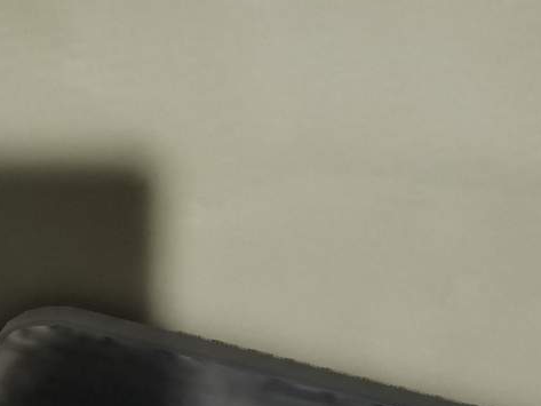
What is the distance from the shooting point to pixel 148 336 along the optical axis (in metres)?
0.109

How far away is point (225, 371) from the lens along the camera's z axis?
107mm

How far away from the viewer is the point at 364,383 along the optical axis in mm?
113

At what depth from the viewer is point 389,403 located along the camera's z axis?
0.359 ft

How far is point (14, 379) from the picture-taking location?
10.6 centimetres
